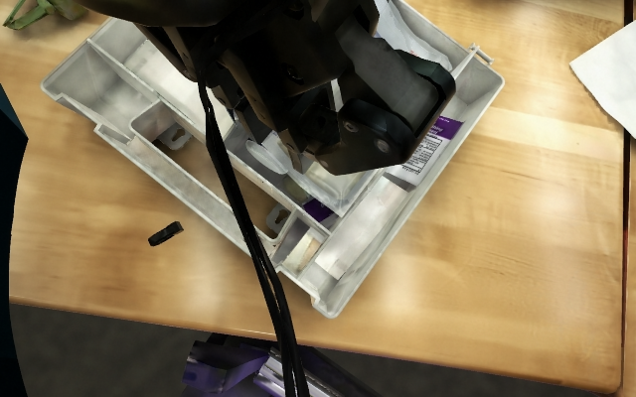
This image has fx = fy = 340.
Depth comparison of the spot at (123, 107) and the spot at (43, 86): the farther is the spot at (123, 107).
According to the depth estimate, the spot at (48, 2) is 230 mm from the camera.
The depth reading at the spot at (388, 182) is 250 mm.
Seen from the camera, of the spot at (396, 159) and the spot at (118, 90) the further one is the spot at (118, 90).
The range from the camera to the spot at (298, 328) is 235 mm.
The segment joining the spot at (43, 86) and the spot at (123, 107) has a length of 49 mm.
